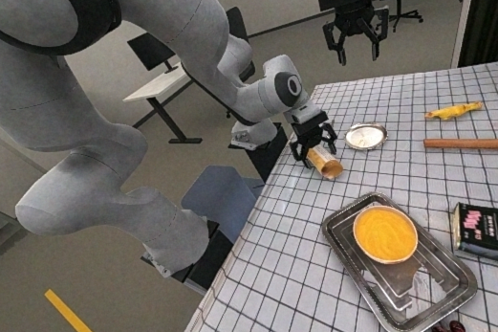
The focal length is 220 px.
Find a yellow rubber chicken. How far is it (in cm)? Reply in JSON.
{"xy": [475, 105], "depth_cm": 65.0}
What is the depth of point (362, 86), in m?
0.982
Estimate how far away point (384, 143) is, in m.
0.685
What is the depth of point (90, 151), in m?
0.418
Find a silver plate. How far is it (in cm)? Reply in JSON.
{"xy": [362, 137], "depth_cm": 73.9}
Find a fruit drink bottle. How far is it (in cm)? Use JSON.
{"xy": [330, 165], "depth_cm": 62.0}
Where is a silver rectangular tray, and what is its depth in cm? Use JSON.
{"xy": [431, 254], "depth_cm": 42.9}
